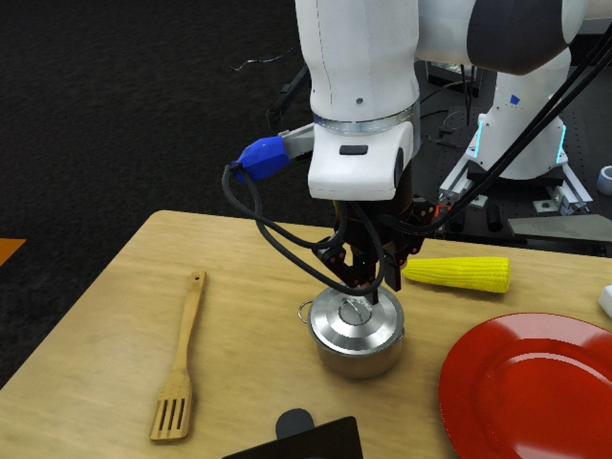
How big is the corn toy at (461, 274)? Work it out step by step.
Physical size ≈ 14.4 cm
Opposite edges: (403, 274), (510, 274)
Apparent size = 510 - 403 = 107 px
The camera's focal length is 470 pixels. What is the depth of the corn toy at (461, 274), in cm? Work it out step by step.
Depth = focal length * physical size / apparent size = 470 * 14.4 / 107 = 63.3 cm
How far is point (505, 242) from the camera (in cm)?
83.7
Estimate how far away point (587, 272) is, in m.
0.663
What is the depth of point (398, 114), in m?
0.350
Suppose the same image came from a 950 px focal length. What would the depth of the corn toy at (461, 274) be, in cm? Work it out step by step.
Depth = focal length * physical size / apparent size = 950 * 14.4 / 107 = 127.9 cm
